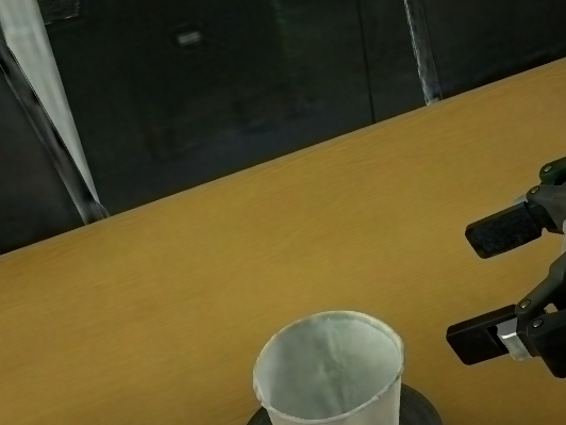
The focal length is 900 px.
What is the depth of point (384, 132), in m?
1.000
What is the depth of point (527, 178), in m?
0.853
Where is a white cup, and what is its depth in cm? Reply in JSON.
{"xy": [318, 386], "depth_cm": 56.7}
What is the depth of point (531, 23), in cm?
116.5
